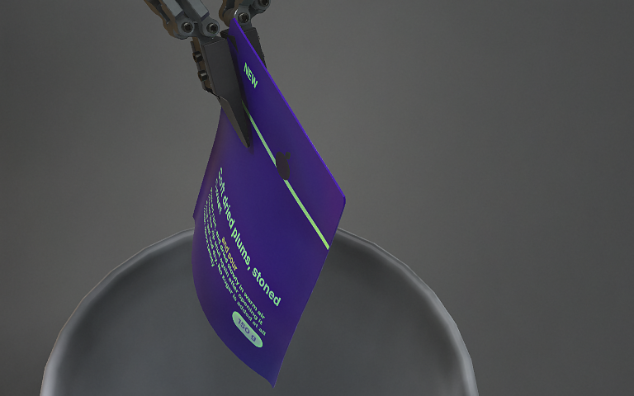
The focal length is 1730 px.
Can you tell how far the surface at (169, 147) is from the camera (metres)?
That's 1.6 m.

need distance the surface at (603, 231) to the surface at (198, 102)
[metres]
Close to 0.4 m.

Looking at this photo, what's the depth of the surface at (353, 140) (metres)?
About 1.6 m.

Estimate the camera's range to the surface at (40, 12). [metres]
Its depth is about 1.6 m.

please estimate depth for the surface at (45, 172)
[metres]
Roughly 1.5 m.

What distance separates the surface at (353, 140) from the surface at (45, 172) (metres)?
Close to 0.3 m.

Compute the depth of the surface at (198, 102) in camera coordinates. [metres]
About 1.6 m from the camera.

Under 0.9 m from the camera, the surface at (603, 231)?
nope

